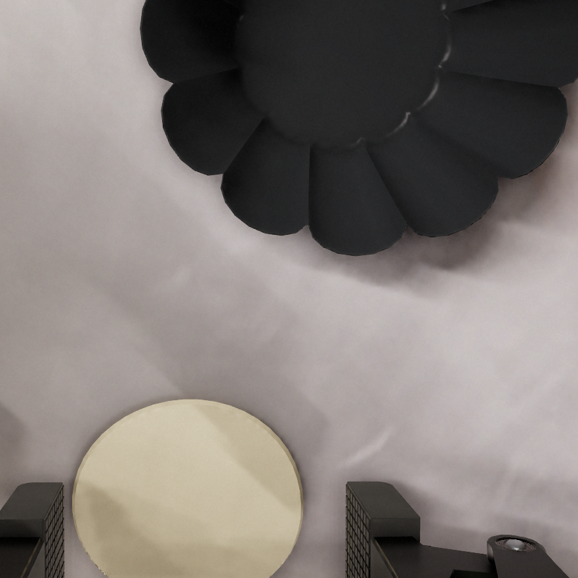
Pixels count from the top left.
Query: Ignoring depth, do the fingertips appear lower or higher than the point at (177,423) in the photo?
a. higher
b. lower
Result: b.
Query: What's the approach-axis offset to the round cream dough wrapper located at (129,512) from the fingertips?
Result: 1.4 centimeters.
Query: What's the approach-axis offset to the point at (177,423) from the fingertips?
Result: 1.1 centimeters.
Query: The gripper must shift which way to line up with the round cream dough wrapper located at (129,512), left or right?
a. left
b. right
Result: a.
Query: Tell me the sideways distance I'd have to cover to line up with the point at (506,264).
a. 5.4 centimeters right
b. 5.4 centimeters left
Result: a.
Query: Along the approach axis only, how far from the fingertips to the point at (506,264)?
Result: 0.7 centimeters.
